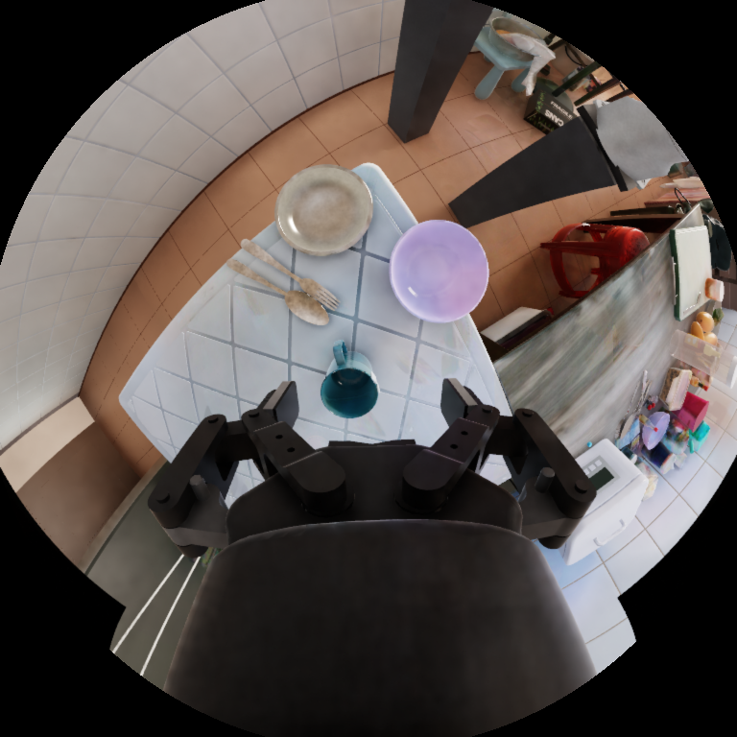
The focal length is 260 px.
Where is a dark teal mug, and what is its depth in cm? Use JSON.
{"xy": [348, 383], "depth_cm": 46.7}
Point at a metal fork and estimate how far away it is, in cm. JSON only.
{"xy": [249, 246], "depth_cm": 37.1}
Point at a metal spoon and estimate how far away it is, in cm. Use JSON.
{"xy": [303, 304], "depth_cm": 41.5}
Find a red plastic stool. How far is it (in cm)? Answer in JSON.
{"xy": [616, 247], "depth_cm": 60.0}
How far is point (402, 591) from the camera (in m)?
0.020
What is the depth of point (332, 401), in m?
0.405
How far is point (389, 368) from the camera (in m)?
0.465
